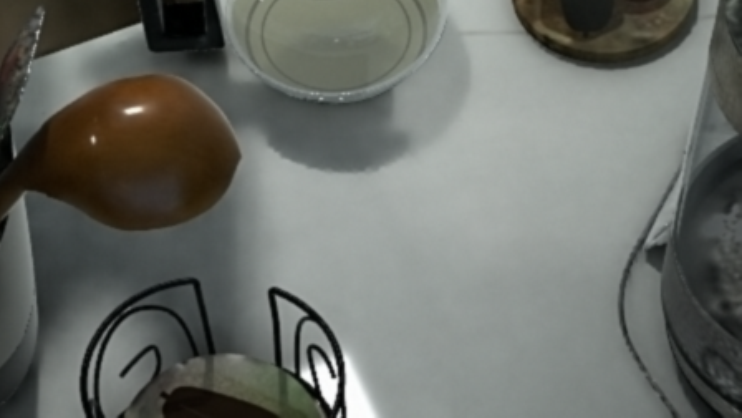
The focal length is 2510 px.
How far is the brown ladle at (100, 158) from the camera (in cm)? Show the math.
Actual size ~ 6.2 cm
Opposite edges: (99, 84), (101, 223)
Size in the image = sqrt((101 - 99)**2 + (223 - 84)**2) = 139 px
Depth = focal length * actual size / size in the image = 2510 * 6.2 / 139 = 112.0 cm
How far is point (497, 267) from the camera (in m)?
1.278
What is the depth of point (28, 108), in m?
1.385
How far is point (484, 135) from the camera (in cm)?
133.5
